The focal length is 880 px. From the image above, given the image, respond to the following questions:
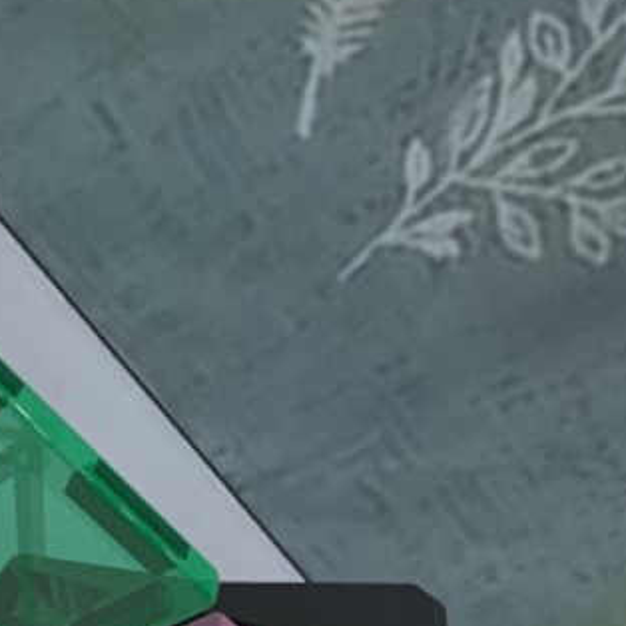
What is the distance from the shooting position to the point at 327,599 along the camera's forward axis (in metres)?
0.151

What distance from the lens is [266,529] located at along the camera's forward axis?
1.039ft

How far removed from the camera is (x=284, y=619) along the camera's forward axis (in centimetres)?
14.4

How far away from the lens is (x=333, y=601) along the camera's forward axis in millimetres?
151
